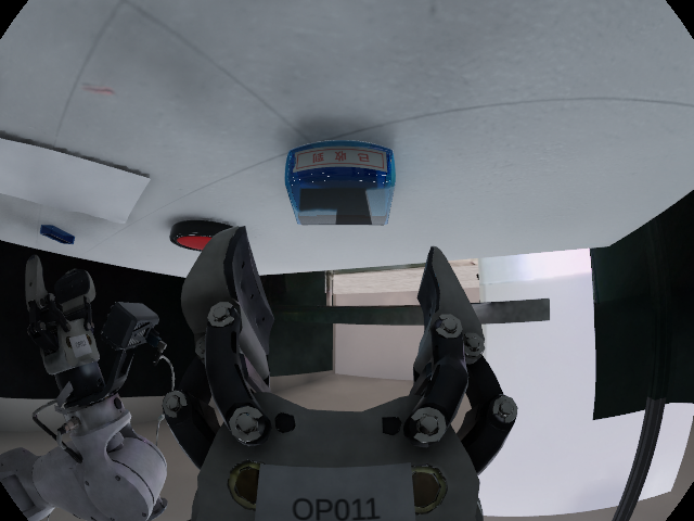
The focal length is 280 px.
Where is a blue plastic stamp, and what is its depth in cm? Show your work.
Location: (344, 166)
Edge pixels: (285, 181), (395, 183)
Apparent span = √((395 - 285)² + (183 - 181)²) = 110 px
Physical span ≈ 4.4 cm
Distance = focal length · physical span / apparent span = 280 · 4.4 / 110 = 11.2 cm
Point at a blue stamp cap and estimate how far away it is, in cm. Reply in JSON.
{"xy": [52, 229], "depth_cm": 18.0}
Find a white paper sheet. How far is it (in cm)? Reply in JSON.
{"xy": [53, 175], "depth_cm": 9.7}
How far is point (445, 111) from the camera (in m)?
0.087
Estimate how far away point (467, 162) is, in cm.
12.1
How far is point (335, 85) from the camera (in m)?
0.078
